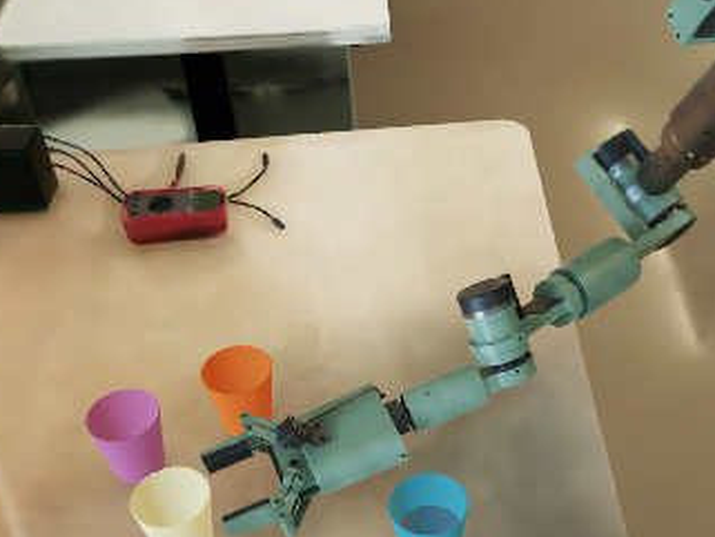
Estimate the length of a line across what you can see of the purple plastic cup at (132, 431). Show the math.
Physical span ≈ 7.3 cm
Edge pixels: (100, 452), (159, 416)
Span in pixels = √((159 − 100)² + (452 − 416)²) = 69 px
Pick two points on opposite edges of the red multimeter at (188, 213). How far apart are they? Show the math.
Physical span ≈ 14.5 cm
Edge pixels: (120, 219), (229, 211)
Span in pixels = √((229 − 120)² + (219 − 211)²) = 109 px
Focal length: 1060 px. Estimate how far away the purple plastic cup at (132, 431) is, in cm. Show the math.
Distance = focal length × physical span / span in pixels = 1060 × 7.3 / 69 = 112.1 cm
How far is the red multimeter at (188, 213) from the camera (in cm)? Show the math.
Distance = focal length × physical span / span in pixels = 1060 × 14.5 / 109 = 141.0 cm
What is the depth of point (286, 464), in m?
1.057
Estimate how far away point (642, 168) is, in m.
1.216
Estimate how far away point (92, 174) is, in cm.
152.7
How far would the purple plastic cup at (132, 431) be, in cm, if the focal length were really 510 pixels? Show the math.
Distance = focal length × physical span / span in pixels = 510 × 7.3 / 69 = 54.0 cm
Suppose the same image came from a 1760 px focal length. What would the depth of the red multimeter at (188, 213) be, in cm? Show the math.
Distance = focal length × physical span / span in pixels = 1760 × 14.5 / 109 = 234.1 cm
